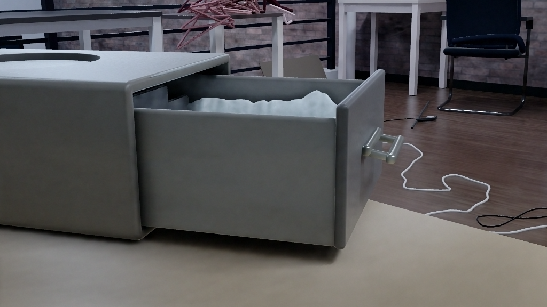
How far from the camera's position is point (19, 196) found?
0.942 ft

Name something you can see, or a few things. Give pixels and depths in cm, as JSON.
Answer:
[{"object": "grey box", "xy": [116, 143], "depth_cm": 26.6}]

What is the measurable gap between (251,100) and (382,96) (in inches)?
2.91

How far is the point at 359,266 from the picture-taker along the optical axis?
25.3 cm

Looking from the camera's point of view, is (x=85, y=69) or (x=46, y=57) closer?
(x=85, y=69)

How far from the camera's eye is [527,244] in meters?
0.273

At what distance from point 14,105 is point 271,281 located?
0.444 feet

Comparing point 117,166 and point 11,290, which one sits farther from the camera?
point 117,166

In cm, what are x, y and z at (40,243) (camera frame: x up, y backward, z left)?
(-3.9, -27.8, 10.1)

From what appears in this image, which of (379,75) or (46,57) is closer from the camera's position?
(379,75)

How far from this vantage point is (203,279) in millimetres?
243

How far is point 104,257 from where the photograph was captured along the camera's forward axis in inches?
10.38

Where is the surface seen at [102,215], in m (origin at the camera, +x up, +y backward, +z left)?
(-0.027, -0.277, 0.074)

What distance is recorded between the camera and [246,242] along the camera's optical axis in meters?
0.277

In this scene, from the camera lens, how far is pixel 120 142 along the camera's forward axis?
0.265 meters

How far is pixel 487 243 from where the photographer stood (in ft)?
0.898

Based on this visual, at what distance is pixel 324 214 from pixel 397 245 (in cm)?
4.1

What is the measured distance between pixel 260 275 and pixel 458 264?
0.258ft
